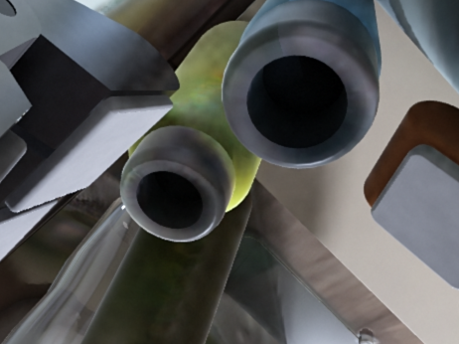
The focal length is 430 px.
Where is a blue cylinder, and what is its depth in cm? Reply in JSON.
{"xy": [289, 48], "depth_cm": 8.5}
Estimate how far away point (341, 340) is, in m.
0.399
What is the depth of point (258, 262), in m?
0.375
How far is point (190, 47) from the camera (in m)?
1.112
